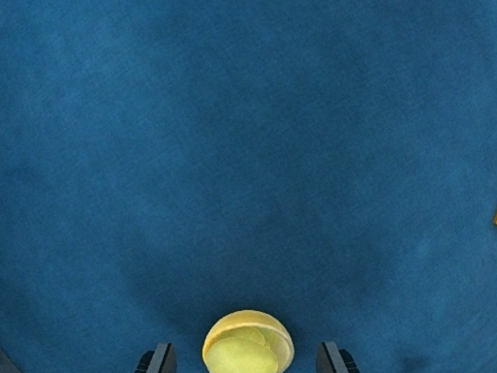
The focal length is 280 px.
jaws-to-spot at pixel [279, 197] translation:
Right by 0.016 m / up by 0.081 m / forward by 0.021 m.
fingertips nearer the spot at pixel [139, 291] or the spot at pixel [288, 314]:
The spot at pixel [288, 314].
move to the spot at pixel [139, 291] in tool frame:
Left by 0.060 m / up by 0.025 m / forward by 0.021 m.
